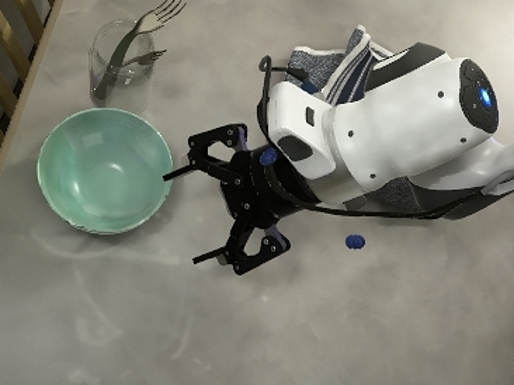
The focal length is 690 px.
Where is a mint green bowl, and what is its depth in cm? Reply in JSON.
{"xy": [125, 163], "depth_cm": 85.1}
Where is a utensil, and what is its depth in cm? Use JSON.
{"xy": [152, 24], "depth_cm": 77.4}
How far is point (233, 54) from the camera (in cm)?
95.8
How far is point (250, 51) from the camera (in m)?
0.966
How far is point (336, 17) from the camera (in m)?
1.026
